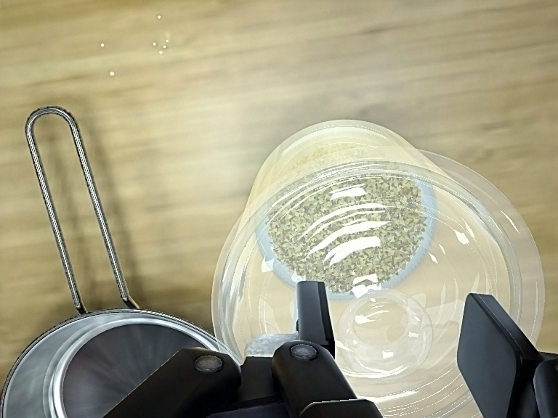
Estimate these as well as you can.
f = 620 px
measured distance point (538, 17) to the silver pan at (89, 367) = 10 in
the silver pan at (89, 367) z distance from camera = 12 in
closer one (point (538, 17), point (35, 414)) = point (538, 17)
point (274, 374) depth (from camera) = 5 in
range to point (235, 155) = 10 in
